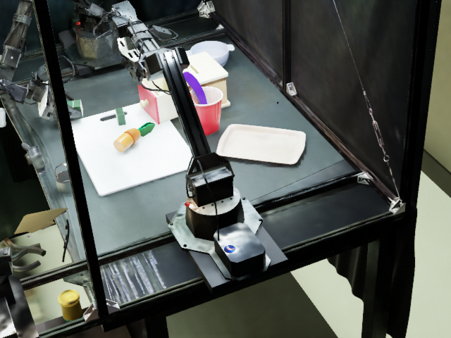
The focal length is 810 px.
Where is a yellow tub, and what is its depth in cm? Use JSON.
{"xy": [75, 313], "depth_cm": 192.3}
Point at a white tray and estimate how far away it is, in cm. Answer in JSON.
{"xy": [268, 145], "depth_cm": 216.9}
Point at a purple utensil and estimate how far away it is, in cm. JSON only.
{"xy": [190, 77], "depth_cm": 219.0}
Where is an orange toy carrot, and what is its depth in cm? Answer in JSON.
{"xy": [145, 128], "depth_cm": 222.0}
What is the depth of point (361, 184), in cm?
202.4
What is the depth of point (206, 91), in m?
2.225
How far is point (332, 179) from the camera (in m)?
2.013
